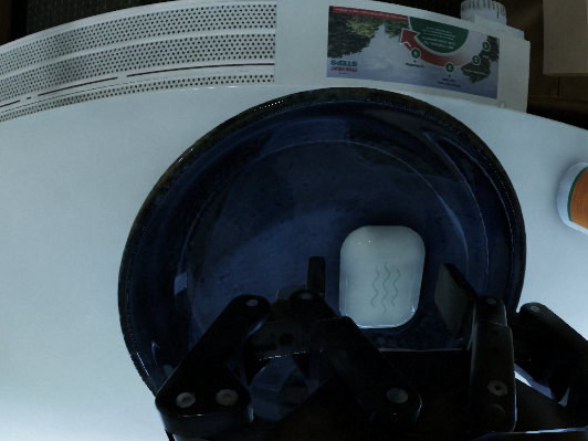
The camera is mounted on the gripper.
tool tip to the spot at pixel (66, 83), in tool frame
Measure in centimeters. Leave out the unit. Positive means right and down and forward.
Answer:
[-29.3, -14.1, 15.0]
